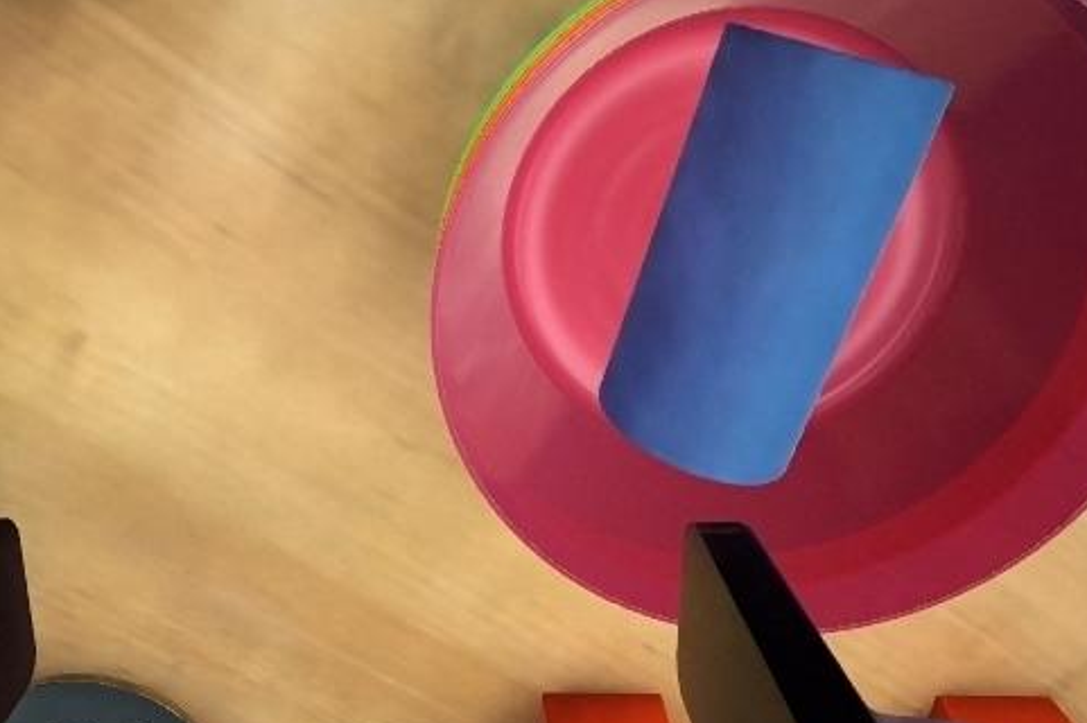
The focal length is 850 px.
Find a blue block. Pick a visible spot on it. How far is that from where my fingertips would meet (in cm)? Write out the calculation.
Where the fingertips would meet: pixel (361, 541), depth ≈ 10.6 cm
Blue block: pixel (746, 263), depth ≈ 14.1 cm
Forward = object depth - fingertip depth = 14.1 - 10.6 = 3.5 cm
Right of the fingertips ≈ 6.0 cm
Down from the fingertips ≈ -3.4 cm
Total distance = √(forward² + right² + down²) = √(3.5² + 6.0² + (-3.4)²) = 7.7 cm
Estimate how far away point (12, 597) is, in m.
0.095
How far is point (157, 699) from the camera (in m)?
0.241
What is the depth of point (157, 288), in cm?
20.4
